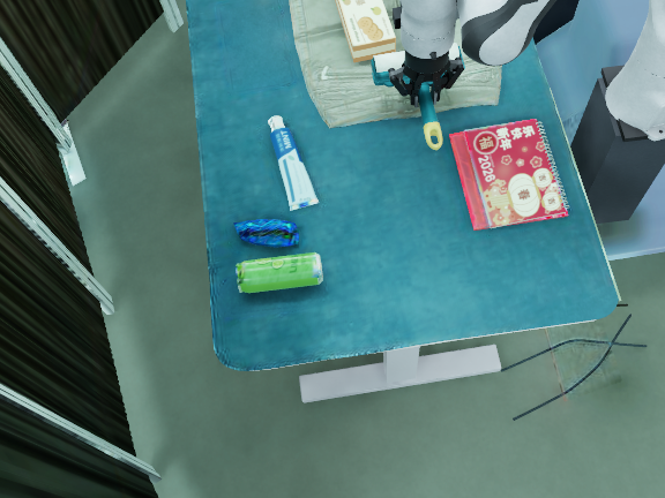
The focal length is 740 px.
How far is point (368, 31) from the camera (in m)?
1.500
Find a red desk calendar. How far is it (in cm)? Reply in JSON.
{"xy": [506, 155], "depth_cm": 141.5}
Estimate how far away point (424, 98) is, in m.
1.358
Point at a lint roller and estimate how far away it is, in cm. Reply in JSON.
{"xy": [428, 113], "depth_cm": 134.3}
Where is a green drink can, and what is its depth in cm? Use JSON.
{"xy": [267, 270], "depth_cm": 128.5}
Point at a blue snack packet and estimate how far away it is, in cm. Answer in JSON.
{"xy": [276, 236], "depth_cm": 135.3}
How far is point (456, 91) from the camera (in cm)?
148.8
